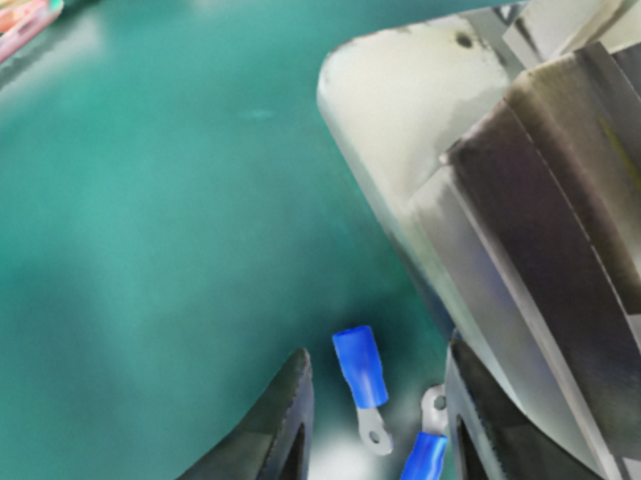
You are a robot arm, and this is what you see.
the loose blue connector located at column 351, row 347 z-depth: 10.7 centimetres
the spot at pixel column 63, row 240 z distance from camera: 10.6 centimetres
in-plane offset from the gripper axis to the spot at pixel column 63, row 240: 11.2 centimetres left; 1.8 centimetres up
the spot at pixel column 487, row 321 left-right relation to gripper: right
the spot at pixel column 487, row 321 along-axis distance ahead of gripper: 1.3 centimetres
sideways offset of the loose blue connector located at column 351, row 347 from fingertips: 0.8 centimetres left
